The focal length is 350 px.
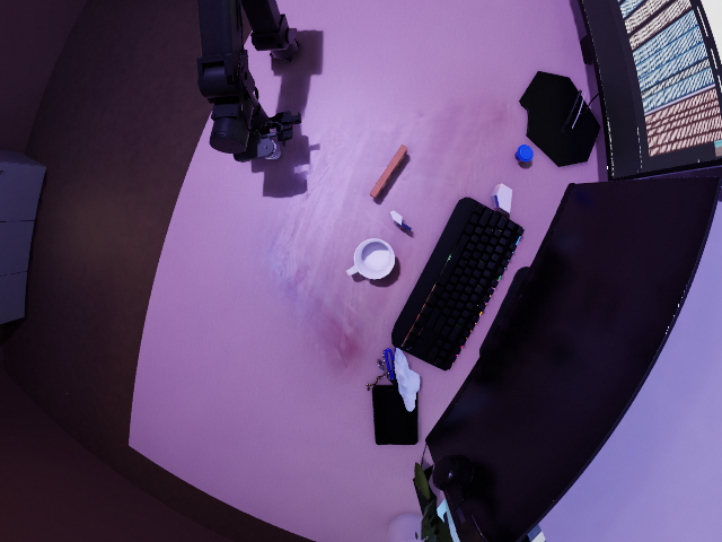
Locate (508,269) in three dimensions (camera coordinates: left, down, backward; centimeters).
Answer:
(-32.6, -0.4, -73.5)

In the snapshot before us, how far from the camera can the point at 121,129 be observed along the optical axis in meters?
1.53

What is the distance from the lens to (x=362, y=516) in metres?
0.85

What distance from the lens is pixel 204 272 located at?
0.79 meters

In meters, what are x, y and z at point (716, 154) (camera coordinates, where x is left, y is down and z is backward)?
(-0.472, -0.155, -0.278)

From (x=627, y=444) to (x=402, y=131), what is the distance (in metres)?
0.72

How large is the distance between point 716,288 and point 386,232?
0.63 metres

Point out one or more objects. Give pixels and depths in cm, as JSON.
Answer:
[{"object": "black headphones", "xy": [452, 480], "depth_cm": 46.9}, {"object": "black keyboard", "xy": [445, 304], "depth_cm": 73.0}, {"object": "plant", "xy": [436, 532], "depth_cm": 62.8}, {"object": "white crumpled tissue", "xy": [410, 386], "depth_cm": 73.6}]

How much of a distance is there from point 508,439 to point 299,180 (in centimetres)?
64.6

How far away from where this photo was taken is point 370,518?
0.85 m

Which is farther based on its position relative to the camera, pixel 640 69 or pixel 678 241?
pixel 640 69

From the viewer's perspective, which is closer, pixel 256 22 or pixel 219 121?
pixel 219 121

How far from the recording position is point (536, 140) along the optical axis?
0.69m

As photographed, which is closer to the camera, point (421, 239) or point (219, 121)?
point (219, 121)

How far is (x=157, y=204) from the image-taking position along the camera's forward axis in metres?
1.56

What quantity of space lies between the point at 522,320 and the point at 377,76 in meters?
0.59

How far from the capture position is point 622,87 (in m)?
0.47

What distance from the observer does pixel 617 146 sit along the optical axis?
53.2cm
